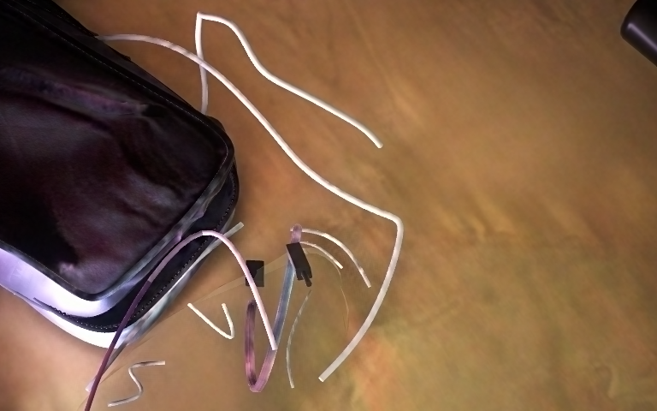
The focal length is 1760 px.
distance camera the cable located at (339, 361)
Report lengths in centimeters. Just the number. 89.2
Compute the norm of the vector from the cable located at (339, 361) to the spot at (46, 5). Report lengths in centimeters. Just the number. 30.1
does the spot at (320, 403) exceed 200 cm in distance from the camera
Yes or no? no
How far does the spot at (15, 76) lie from the point of view of this shot in centimeters? Just the number. 97.2
how far is the spot at (320, 403) from the spot at (103, 256) in real life
Report lengths in centimeters. Just the number. 13.6
Please report the distance between the lens and the spot at (633, 182). Report lengths in centimeters. Just the number. 97.9
Please determine how far apart the spot at (633, 182) and the spot at (380, 59) are. Report lengths in centimeters. Just the number. 16.5
What's the depth to the spot at (380, 59) in centimeters? Just the number. 102.8
